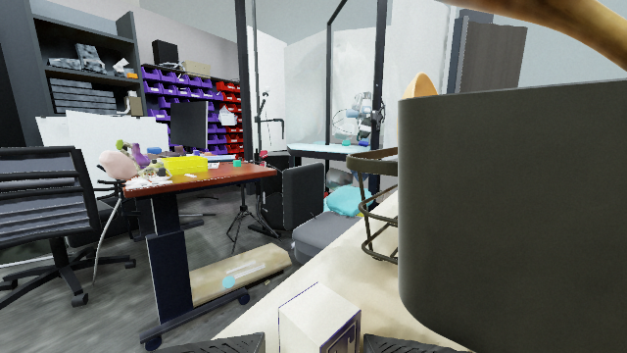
What's farther from the viewpoint: the black wire dish rack near column 360, row 166 or the surface at column 400, row 268?
Answer:
the black wire dish rack near column 360, row 166
Say the depth of the surface at column 52, row 203. A rough figure will do.
Answer:
about 46 in
Which is the far one, the surface at column 593, row 324 or the surface at column 245, row 336?
Answer:
the surface at column 245, row 336
Depth to the surface at column 618, row 260, please. A rough figure will do.
Answer:
about 2 in
So is the surface at column 525, row 332 further from the camera than 2 in, would you say?
Answer:
yes
